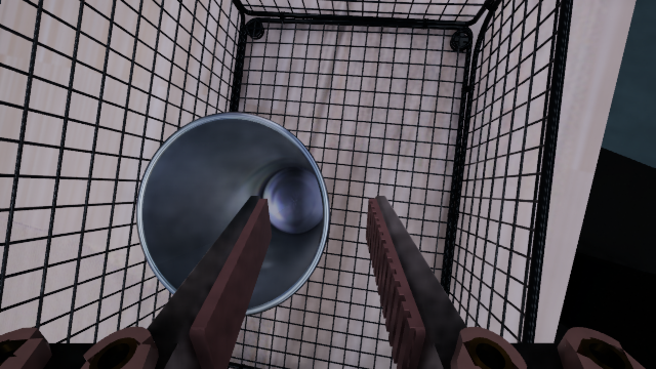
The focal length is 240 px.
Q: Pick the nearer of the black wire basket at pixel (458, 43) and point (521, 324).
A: point (521, 324)
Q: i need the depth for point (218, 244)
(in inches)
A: 2.8
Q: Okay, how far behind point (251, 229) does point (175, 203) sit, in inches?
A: 1.7
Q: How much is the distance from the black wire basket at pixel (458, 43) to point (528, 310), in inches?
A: 7.7
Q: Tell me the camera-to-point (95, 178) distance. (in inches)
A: 4.7
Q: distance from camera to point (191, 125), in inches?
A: 4.1
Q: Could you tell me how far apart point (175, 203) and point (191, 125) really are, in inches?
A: 1.7
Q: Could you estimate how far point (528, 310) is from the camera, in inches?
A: 4.1
